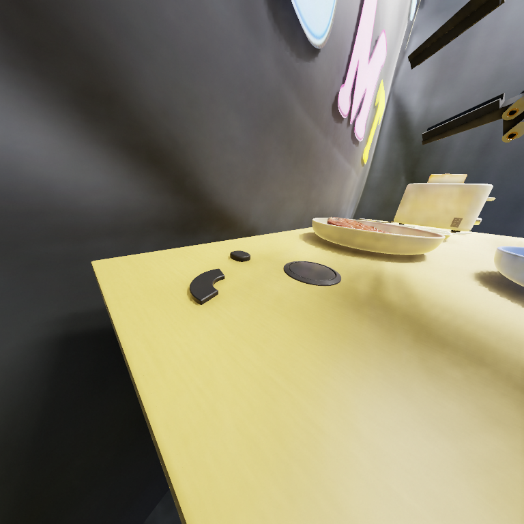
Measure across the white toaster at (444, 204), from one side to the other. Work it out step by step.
Actual span ~ 16.3 cm
Edge pixels: (444, 183), (444, 228)
Span in the image = 228 - 183 = 45 px
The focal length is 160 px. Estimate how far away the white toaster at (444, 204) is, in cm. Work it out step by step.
Depth = focal length * actual span / span in the image = 160 * 16.3 / 45 = 58.0 cm
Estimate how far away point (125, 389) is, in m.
0.27
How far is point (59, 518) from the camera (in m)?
0.24
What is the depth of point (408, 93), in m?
1.03
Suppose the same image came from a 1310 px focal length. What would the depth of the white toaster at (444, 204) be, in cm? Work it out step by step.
Depth = focal length * actual span / span in the image = 1310 * 16.3 / 45 = 474.5 cm
